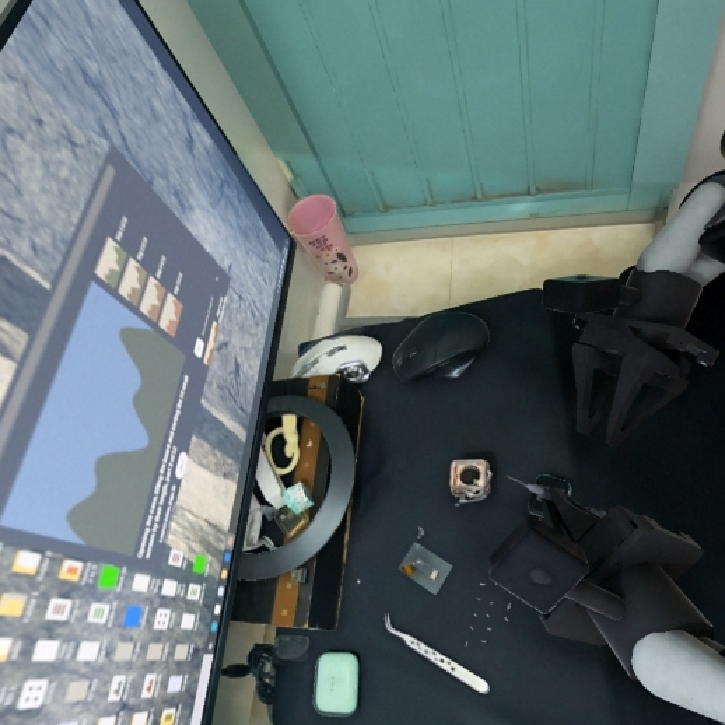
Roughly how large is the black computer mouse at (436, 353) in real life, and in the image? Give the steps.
Physical size ≈ 11.5 cm
Edges: (408, 381), (474, 316)
Apparent size = √((474 − 408)² + (381 − 316)²) = 93 px
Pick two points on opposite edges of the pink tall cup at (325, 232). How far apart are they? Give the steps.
Physical size ≈ 18.5 cm
Edges: (299, 201), (359, 273)
Apparent size = √((359 − 299)² + (273 − 201)²) = 94 px
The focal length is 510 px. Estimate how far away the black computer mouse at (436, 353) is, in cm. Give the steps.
Distance = focal length × physical size ÷ apparent size = 510 × 11.5 ÷ 93 = 63.1 cm
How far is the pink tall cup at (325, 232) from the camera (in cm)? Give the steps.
Distance = focal length × physical size ÷ apparent size = 510 × 18.5 ÷ 94 = 100.4 cm
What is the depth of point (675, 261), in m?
0.40
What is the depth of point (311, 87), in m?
0.83
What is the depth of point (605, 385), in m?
0.47
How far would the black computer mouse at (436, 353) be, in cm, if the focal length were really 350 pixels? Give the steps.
Distance = focal length × physical size ÷ apparent size = 350 × 11.5 ÷ 93 = 43.3 cm
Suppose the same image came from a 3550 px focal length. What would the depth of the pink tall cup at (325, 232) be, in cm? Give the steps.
Distance = focal length × physical size ÷ apparent size = 3550 × 18.5 ÷ 94 = 698.7 cm
